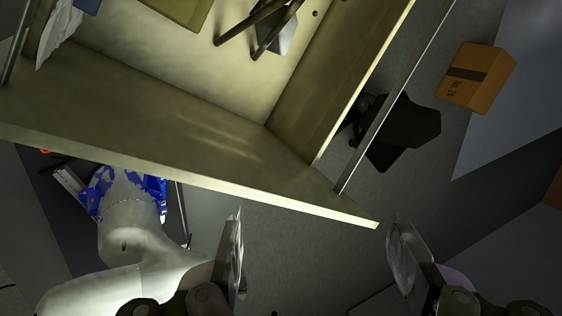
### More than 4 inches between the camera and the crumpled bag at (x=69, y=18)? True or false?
true

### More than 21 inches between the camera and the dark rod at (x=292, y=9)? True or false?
false

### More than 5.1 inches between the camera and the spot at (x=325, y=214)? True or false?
true

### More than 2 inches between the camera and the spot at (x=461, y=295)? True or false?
true

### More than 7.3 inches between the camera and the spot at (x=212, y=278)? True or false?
false

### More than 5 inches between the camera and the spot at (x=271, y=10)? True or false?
true

